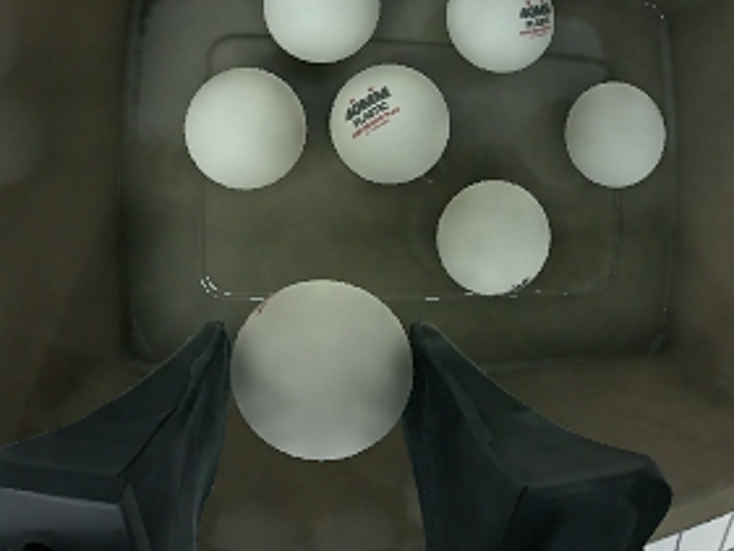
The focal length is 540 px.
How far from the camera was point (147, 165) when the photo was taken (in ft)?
0.611

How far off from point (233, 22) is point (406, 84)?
77 mm

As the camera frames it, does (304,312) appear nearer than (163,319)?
Yes

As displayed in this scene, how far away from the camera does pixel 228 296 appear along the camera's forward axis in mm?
198

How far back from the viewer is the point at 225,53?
183mm

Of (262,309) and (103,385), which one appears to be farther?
(103,385)

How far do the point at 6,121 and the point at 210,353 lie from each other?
0.088 metres

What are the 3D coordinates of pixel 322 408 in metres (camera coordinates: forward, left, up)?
(0.099, 0.008, -0.025)

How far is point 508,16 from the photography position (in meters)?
0.158

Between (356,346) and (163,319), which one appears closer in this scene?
(356,346)

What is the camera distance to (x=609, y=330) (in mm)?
226

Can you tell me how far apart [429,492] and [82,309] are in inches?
5.13

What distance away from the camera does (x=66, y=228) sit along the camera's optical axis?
15.3cm

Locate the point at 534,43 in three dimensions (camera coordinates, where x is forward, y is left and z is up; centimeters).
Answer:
(16.5, -5.9, 7.7)

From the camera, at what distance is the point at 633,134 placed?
0.555ft

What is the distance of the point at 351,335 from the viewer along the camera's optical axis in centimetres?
10.3

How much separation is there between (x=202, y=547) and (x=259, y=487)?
0.028 metres

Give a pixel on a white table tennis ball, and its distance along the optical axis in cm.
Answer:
(346, 374), 10.0 cm
